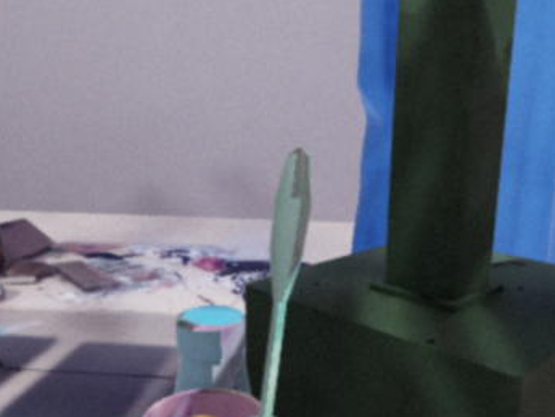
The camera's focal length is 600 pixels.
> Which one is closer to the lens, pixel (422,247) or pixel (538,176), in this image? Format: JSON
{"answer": "pixel (422,247)"}
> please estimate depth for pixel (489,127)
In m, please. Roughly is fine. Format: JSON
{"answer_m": 0.98}
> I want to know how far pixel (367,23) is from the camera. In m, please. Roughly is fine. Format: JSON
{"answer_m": 1.52}
